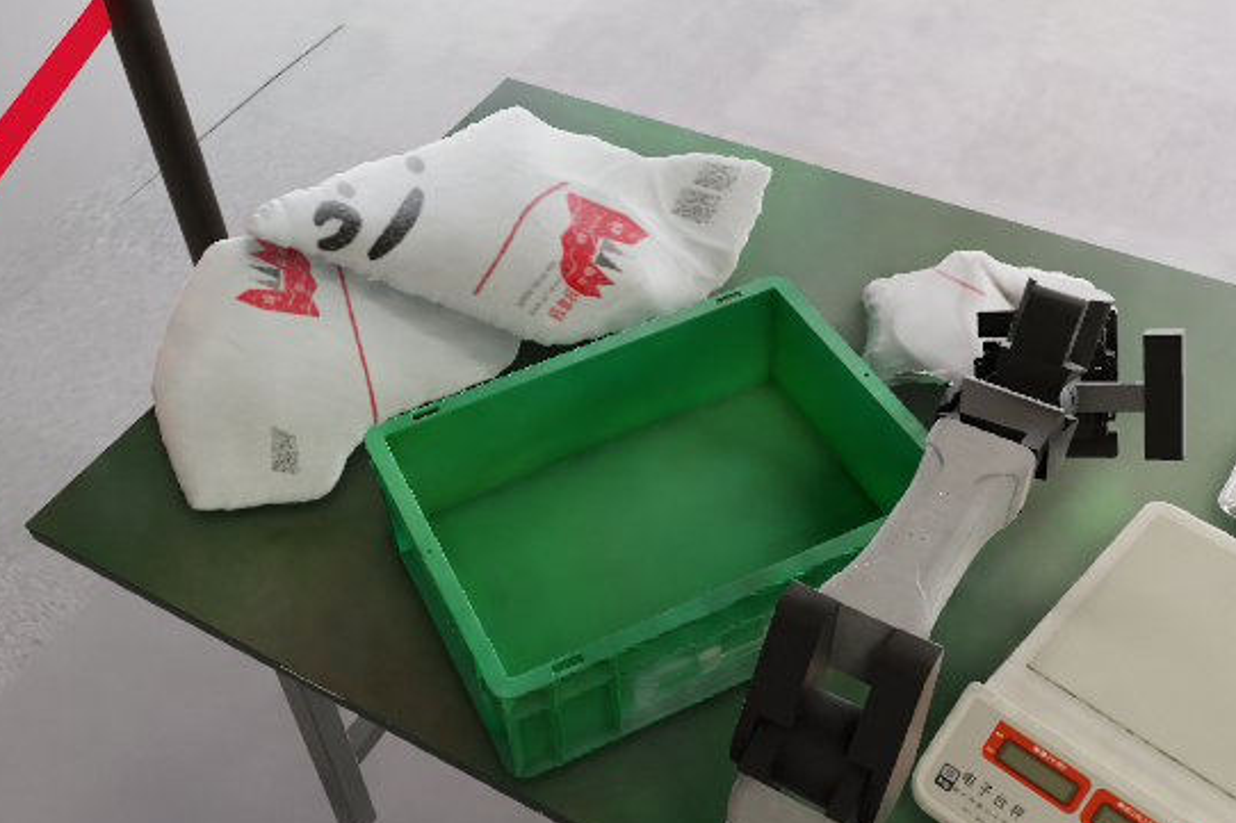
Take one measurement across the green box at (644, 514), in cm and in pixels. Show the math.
Physical size: about 40.8 cm
Edges: (429, 613), (898, 399)
Size in the image = sqrt((898 - 429)^2 + (613 - 399)^2) = 516 px
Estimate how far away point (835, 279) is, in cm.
138.9
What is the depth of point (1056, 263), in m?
1.377
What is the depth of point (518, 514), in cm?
120.7
